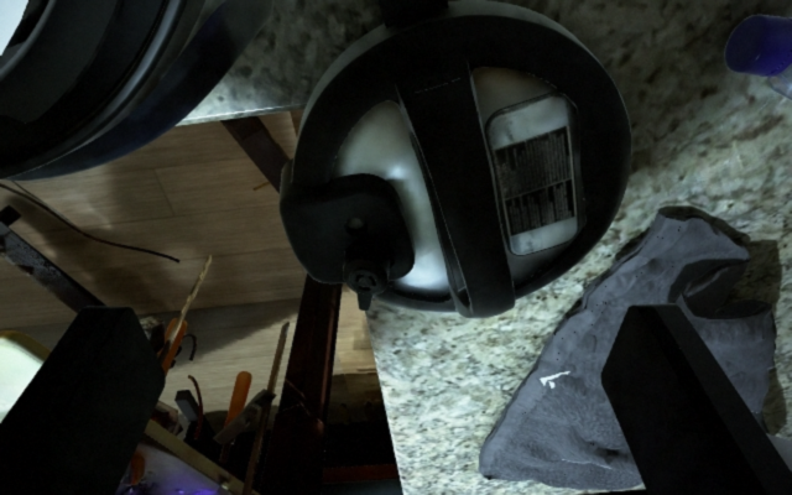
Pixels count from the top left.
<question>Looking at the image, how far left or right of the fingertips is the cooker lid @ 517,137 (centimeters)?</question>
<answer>It comes to 7.5 cm right.</answer>
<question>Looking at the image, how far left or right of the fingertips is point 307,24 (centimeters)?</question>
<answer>It comes to 5.0 cm left.</answer>
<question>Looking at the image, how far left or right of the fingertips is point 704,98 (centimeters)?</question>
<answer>It comes to 21.2 cm right.</answer>
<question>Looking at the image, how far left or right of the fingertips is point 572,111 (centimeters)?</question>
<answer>It comes to 10.6 cm right.</answer>
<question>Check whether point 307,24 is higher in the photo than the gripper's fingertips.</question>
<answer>Yes.</answer>
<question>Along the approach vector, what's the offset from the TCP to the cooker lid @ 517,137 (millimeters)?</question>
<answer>About 189 mm, forward only.</answer>
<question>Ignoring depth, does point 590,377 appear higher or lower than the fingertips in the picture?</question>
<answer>In the picture, point 590,377 appears lower than the fingertips.</answer>
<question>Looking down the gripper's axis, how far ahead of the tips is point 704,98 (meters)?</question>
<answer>About 0.246 m along the axis.</answer>
